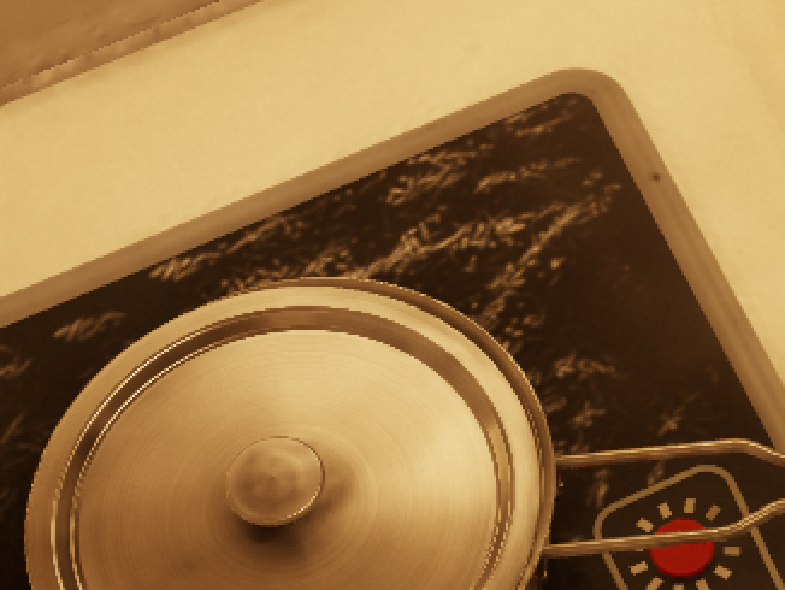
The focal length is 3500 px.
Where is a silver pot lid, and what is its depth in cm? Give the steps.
Pixel: (203, 506)
Edges: (27, 514), (541, 514)
Span in the image = 541 - 27 = 514 px
Real span ≈ 9.9 cm
Distance from the camera = focal length · real span / span in the image = 3500 · 9.9 / 514 = 67.4 cm
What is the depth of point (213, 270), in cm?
73.4
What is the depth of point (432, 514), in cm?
66.5
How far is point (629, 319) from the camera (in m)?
0.721
